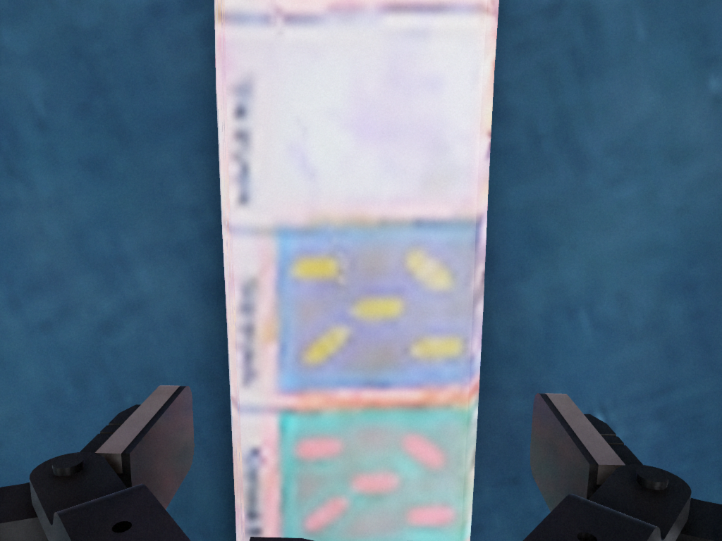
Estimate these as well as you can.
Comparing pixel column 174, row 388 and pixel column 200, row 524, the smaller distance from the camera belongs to pixel column 174, row 388.
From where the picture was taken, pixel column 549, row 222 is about 20.4 centimeters away.
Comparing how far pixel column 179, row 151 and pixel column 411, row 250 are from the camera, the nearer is pixel column 411, row 250.
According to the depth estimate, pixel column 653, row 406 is 21.6 centimeters from the camera.
